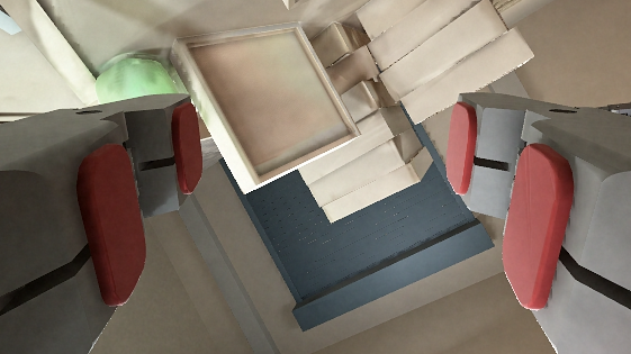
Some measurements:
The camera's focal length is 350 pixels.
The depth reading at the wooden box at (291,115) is 49.0cm.
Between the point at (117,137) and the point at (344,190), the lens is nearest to the point at (117,137).
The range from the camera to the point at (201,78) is 42.0cm.
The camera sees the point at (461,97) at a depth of 13.2cm.
